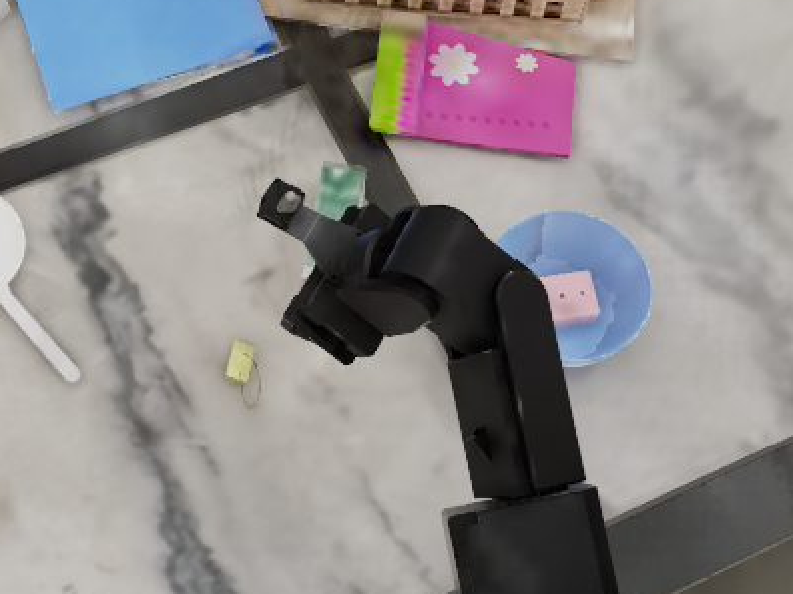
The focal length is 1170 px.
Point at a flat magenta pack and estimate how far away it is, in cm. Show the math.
Position in the image: (417, 66)
Edges: (374, 69), (573, 97)
Size in pixels = sqrt((573 - 374)**2 + (97 - 69)**2) = 201 px
Actual size ~ 20.5 cm
Depth = focal length * actual size / size in pixels = 1170 * 20.5 / 201 = 119.3 cm
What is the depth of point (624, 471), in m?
1.041
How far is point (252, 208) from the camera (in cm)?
113.0
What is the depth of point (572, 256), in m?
1.103
